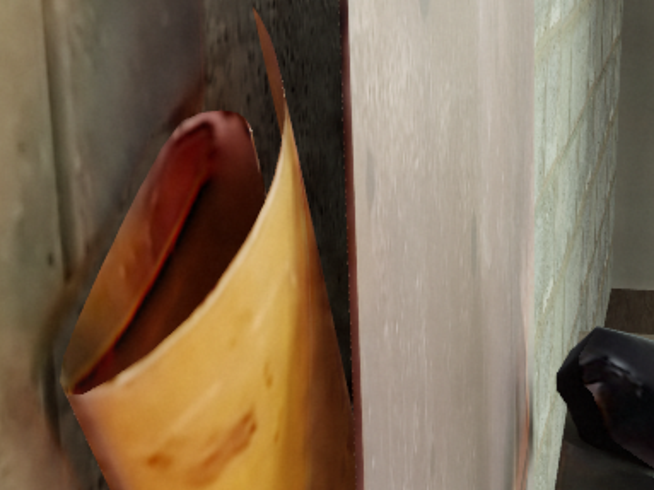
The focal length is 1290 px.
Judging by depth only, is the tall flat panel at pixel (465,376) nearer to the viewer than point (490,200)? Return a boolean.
True
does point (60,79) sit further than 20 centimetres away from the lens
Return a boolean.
True
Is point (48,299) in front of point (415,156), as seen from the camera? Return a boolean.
True
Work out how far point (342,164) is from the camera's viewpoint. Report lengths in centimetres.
Approx. 68.3 centimetres.
